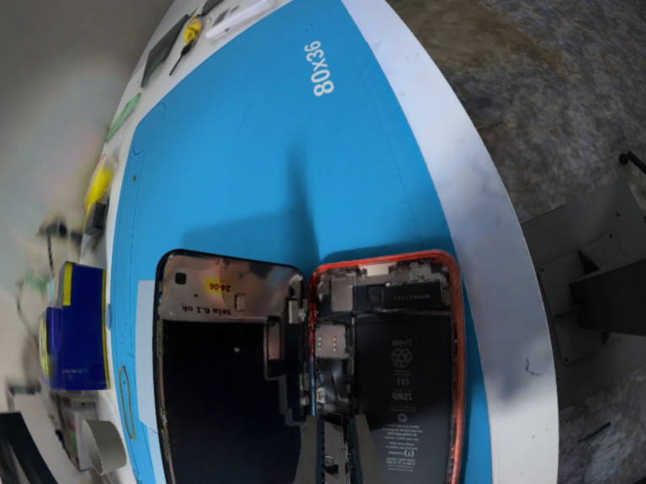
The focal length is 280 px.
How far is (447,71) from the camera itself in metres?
1.099

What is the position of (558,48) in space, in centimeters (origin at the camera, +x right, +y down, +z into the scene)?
(119.1, -98.2, 82.0)

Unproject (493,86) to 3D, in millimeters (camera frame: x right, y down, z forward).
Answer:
(769, -701, 974)

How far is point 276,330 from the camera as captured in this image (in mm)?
123

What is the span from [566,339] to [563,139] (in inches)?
32.47

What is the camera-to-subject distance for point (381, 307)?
125 mm

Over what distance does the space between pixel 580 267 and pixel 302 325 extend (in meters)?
0.727

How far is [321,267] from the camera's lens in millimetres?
142

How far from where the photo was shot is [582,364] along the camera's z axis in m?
0.429

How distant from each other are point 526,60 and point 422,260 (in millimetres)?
1507

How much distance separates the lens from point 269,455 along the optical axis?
10.3cm

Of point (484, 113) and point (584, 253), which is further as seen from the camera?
point (484, 113)

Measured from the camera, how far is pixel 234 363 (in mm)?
107

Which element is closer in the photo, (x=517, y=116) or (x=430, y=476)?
(x=430, y=476)

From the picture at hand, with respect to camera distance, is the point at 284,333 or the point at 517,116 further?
the point at 517,116

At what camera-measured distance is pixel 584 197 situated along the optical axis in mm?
507

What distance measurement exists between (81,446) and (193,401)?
1.301ft

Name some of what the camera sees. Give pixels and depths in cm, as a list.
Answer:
- short hollow cylinder (109, 443): 20.8 cm
- small yellow block (106, 165): 36.2 cm
- dark grey slab (164, 47): 44.9 cm
- light green rectangle (119, 120): 45.8 cm
- white remote control (219, 28): 29.9 cm
- small rectangular block (90, 221): 34.4 cm
